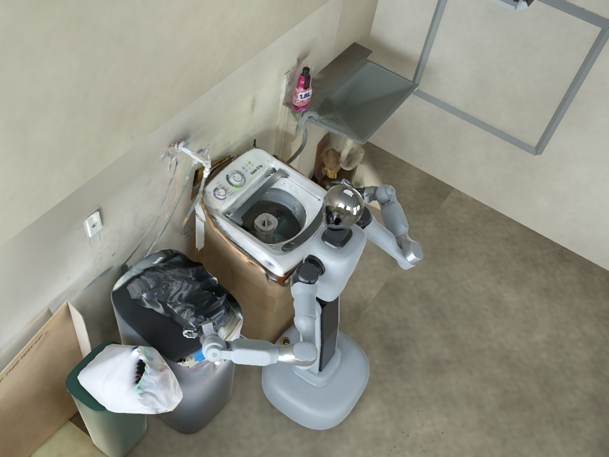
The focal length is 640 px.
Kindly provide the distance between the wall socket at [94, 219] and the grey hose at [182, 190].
about 0.53 m
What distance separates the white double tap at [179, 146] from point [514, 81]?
about 2.33 m
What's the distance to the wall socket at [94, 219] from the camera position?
about 2.75 m
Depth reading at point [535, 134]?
about 4.29 m
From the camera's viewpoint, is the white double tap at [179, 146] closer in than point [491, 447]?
yes
